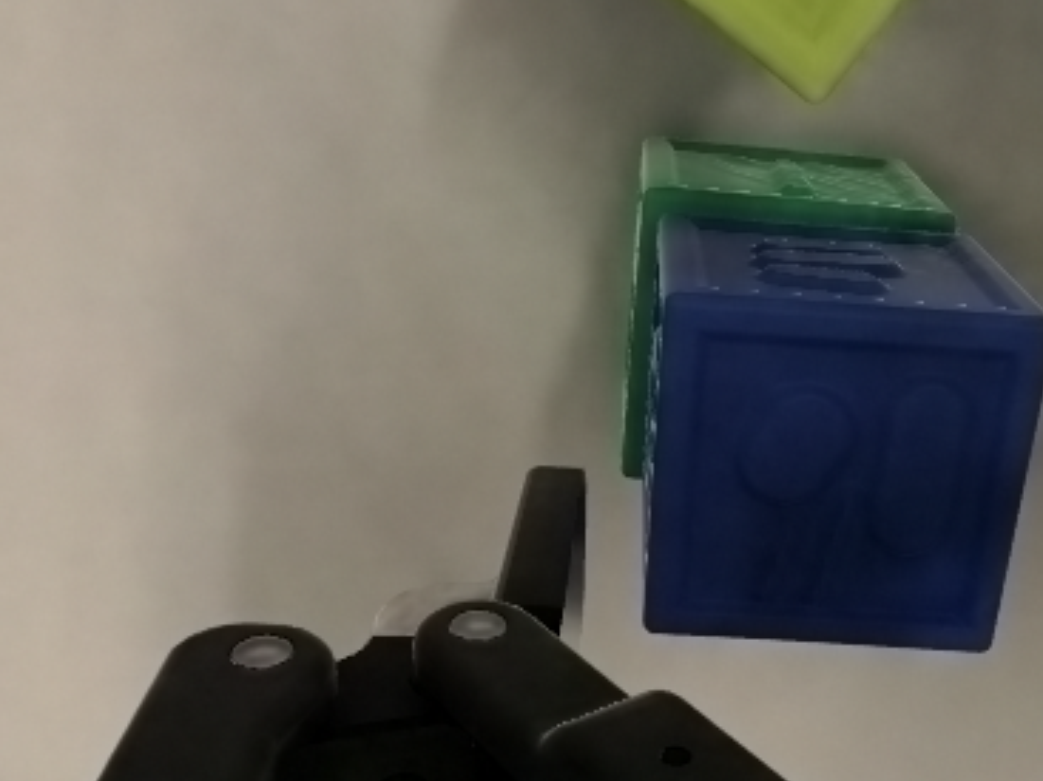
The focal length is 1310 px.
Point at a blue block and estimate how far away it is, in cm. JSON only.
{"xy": [882, 353], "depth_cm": 17.9}
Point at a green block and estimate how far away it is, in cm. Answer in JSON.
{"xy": [714, 168], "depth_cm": 24.8}
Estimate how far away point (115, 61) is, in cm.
25.9
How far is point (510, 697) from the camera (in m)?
0.11
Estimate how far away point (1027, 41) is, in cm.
26.0
